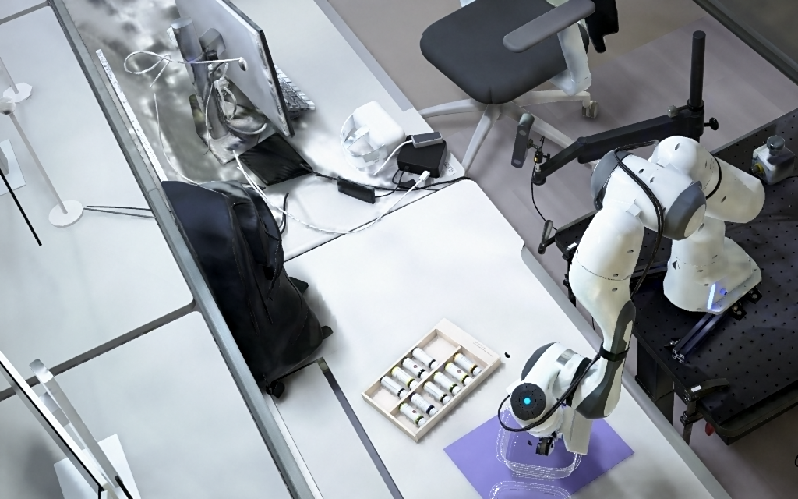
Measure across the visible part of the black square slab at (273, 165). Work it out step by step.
True span ≈ 14.0 cm
Opposite edges: (259, 179), (293, 147)
Span in pixels = √((293 - 259)² + (179 - 147)²) = 47 px
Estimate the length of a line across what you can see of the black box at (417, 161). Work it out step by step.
True span ≈ 13.2 cm
Opposite edges: (396, 162), (444, 160)
Span in pixels = √((444 - 396)² + (162 - 160)²) = 48 px
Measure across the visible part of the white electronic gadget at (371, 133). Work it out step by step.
True span ≈ 17.1 cm
Opposite edges: (346, 157), (391, 116)
Span in pixels = √((391 - 346)² + (157 - 116)²) = 61 px
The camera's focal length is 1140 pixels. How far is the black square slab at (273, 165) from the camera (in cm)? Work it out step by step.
Distance from the camera = focal length × true span / span in pixels = 1140 × 14.0 / 47 = 339.6 cm
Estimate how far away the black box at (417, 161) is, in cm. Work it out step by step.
Distance from the camera = focal length × true span / span in pixels = 1140 × 13.2 / 48 = 313.5 cm
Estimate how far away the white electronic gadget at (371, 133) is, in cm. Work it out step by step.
Distance from the camera = focal length × true span / span in pixels = 1140 × 17.1 / 61 = 319.6 cm
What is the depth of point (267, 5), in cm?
375.8
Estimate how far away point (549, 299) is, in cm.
276.4
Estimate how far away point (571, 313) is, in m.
2.729
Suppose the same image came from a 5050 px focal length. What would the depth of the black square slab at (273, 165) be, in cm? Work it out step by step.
Distance from the camera = focal length × true span / span in pixels = 5050 × 14.0 / 47 = 1504.3 cm
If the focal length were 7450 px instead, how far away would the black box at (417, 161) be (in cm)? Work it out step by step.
Distance from the camera = focal length × true span / span in pixels = 7450 × 13.2 / 48 = 2048.8 cm
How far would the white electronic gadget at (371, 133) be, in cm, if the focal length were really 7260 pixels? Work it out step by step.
Distance from the camera = focal length × true span / span in pixels = 7260 × 17.1 / 61 = 2035.2 cm
